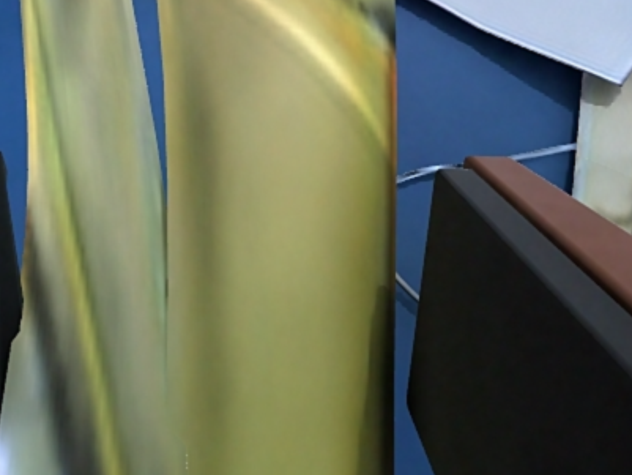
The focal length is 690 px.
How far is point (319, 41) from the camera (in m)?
0.07
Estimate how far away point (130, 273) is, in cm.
6.6
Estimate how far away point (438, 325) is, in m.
0.06
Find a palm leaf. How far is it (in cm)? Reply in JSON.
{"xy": [243, 417], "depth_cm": 6.1}
